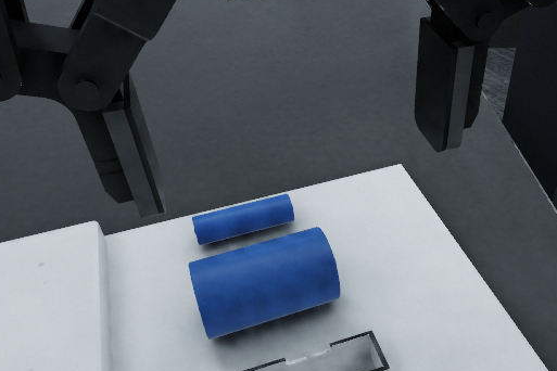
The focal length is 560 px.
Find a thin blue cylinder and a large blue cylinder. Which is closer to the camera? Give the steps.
Thin blue cylinder: at (233, 218), depth ≈ 27.5 cm
Large blue cylinder: at (241, 284), depth ≈ 22.2 cm
Comparison: 22.2 < 27.5
Answer: large blue cylinder
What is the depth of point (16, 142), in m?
0.36
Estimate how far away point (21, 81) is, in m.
0.12
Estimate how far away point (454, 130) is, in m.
0.17
